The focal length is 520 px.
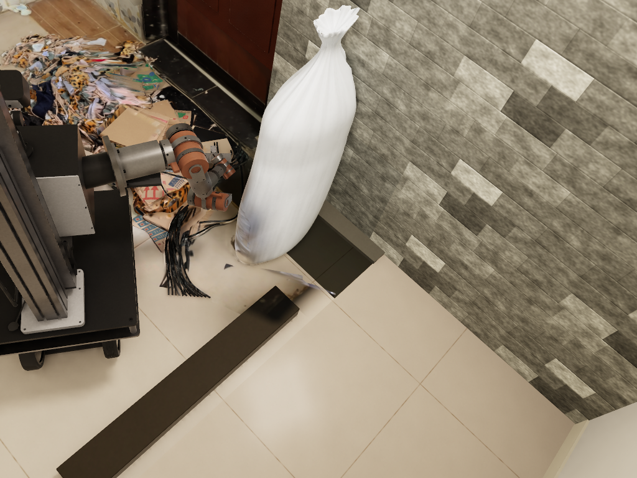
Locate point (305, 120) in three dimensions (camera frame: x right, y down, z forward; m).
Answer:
(-0.046, -0.407, 1.800)

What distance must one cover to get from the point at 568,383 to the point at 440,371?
1.580ft

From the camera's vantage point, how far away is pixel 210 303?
2.093m

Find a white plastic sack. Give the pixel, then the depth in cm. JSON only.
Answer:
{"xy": [306, 121], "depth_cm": 180.5}

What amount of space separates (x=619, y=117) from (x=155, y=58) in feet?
7.311

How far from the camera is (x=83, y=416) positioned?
178.5 centimetres

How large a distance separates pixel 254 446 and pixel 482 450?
0.863 meters

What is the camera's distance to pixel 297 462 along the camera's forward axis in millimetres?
1841

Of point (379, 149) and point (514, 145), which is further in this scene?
point (379, 149)

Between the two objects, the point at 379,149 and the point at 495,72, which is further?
the point at 379,149

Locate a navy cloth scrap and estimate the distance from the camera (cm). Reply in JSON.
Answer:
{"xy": [39, 109], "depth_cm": 229.8}

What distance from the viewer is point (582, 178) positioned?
150.5 centimetres

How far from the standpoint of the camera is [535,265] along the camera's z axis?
1.805m

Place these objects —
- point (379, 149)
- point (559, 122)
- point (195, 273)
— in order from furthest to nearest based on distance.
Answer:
point (195, 273), point (379, 149), point (559, 122)

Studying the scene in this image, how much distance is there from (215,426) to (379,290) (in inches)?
34.45

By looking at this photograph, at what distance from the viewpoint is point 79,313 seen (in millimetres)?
1575

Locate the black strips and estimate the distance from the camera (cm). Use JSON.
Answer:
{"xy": [173, 273], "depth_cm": 210.7}

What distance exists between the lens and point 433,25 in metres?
1.562

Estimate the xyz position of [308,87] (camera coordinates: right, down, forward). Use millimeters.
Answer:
(-35, -510, 1765)

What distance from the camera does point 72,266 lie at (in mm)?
1555
